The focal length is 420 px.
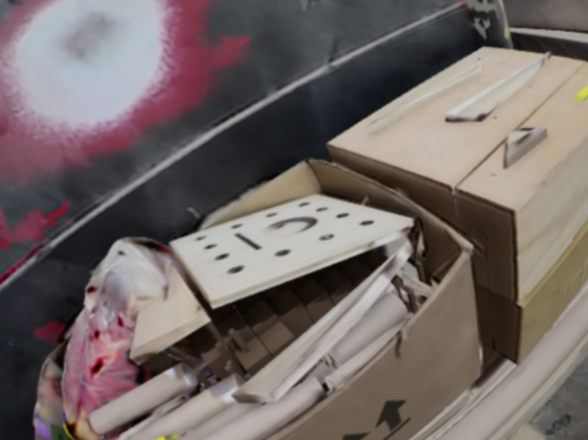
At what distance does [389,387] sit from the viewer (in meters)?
0.234

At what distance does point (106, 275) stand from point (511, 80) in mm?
380

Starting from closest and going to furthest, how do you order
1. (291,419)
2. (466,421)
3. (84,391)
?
(291,419) < (84,391) < (466,421)

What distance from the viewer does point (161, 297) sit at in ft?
0.920

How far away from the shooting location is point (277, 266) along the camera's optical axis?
0.821 ft

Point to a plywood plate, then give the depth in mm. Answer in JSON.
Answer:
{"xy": [307, 230], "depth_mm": 306}

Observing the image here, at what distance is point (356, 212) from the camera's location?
0.322 m

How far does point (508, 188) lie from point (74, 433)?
1.187 ft

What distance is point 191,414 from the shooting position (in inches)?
9.83

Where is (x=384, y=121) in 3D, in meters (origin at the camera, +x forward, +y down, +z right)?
(0.354, -0.087, 0.078)

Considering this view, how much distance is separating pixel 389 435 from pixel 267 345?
114 millimetres

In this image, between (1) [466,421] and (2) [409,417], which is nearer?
(2) [409,417]

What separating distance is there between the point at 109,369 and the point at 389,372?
19.7 cm

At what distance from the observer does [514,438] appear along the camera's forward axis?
580 mm

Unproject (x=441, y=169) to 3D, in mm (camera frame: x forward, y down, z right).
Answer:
(279, -36, 102)

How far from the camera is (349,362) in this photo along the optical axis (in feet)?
0.767

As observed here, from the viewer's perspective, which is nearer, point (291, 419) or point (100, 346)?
point (291, 419)

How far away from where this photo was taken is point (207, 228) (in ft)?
1.228

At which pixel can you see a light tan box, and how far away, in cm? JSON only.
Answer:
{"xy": [542, 208], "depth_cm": 23.7}
